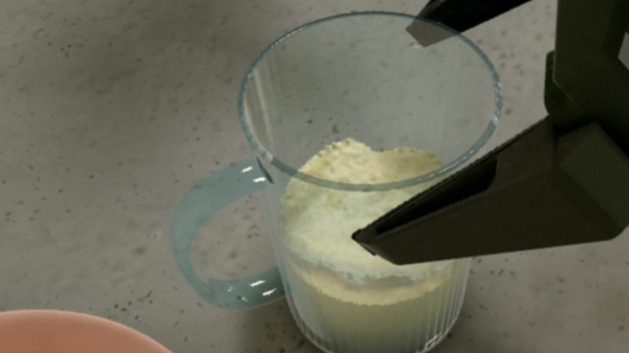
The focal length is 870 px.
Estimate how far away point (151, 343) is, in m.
0.256
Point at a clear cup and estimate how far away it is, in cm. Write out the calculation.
Position in the image: (364, 303)
Edge pixels: (293, 317), (418, 16)
Apparent size = √((418 − 293)² + (317 − 16)²) = 326 px
Physical size ≈ 11.9 cm
Distance from the camera = focal length × physical size ÷ apparent size = 870 × 11.9 ÷ 326 = 31.8 cm
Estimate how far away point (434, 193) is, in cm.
22.2
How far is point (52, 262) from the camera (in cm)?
37.4
